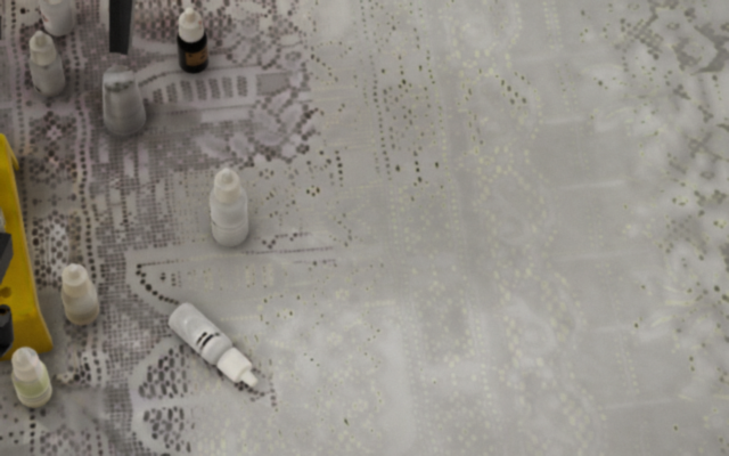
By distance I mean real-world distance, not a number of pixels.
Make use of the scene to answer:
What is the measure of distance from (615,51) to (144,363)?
1.442 ft

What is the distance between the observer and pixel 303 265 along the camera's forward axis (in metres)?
1.315

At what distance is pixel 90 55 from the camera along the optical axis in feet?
4.582

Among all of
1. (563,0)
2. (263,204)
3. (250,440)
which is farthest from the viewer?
(563,0)

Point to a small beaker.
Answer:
(127, 105)

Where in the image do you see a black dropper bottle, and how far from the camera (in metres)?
[199, 57], 1.373 metres

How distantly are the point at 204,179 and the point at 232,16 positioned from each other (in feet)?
0.484

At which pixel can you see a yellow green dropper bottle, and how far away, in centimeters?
(39, 397), 124.0 centimeters

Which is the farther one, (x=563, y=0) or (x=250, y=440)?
(x=563, y=0)

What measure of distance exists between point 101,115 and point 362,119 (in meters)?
0.195

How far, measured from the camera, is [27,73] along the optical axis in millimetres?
1387

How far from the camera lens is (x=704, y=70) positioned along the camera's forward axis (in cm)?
140.9

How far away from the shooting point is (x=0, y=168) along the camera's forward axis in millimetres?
1287

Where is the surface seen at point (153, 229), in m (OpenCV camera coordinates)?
(-0.153, 0.001, 1.325)

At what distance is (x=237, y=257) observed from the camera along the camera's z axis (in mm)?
1317

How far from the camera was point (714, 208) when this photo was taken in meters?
1.350

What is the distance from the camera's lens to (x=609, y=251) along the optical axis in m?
1.329

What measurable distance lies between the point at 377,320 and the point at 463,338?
0.202 ft

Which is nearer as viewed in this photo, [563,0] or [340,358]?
[340,358]

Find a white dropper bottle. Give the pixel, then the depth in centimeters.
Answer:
[236, 224], 129.2 centimeters

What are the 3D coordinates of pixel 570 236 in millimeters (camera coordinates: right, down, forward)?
(150, 6, 1334)
